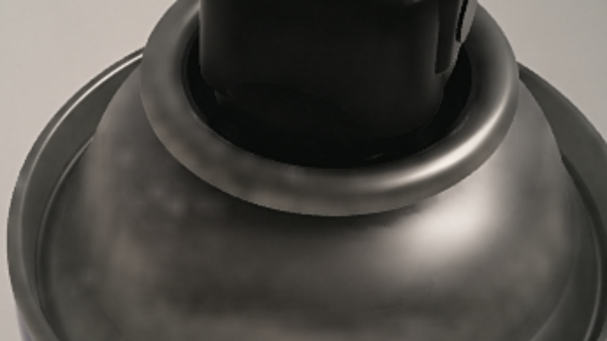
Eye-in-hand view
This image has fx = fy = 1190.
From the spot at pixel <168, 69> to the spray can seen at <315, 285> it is 2 cm.
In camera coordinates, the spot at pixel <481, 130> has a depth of 9 cm.
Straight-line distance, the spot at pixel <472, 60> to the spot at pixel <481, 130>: 1 cm.
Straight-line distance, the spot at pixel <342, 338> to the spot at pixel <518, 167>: 2 cm.
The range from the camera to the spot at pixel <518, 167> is 10 cm.
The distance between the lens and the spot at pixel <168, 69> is 10 cm.
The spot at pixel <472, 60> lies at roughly 10 cm from the camera.
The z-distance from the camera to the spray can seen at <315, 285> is 9 cm.
